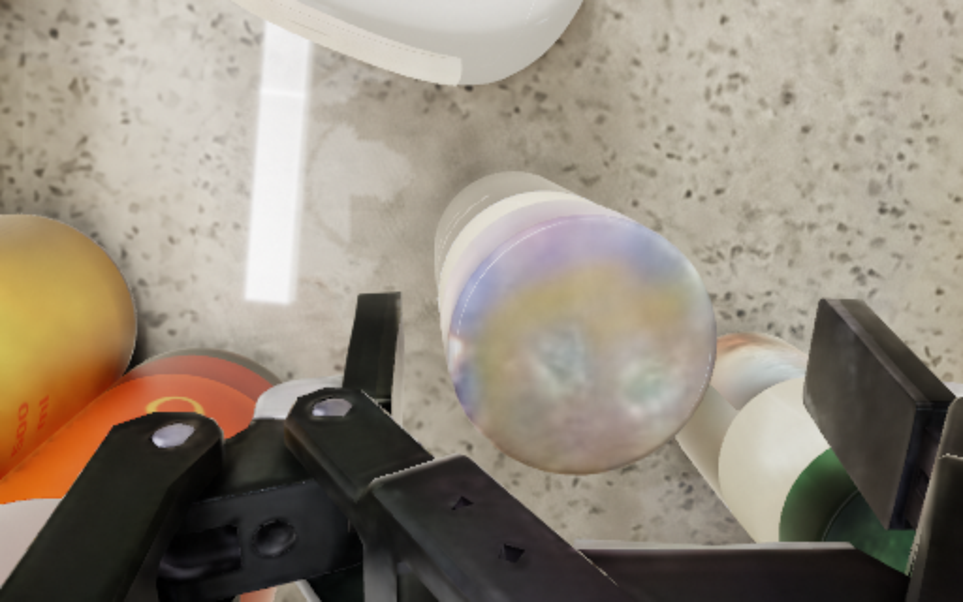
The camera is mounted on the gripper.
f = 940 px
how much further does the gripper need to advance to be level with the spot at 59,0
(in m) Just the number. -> 0.128
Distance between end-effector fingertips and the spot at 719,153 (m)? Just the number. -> 0.133
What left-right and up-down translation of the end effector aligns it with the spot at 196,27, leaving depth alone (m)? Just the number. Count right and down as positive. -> [-0.099, -0.035]
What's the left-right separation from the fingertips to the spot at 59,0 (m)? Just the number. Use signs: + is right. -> -0.137
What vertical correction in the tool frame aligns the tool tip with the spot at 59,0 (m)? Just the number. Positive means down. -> -0.042
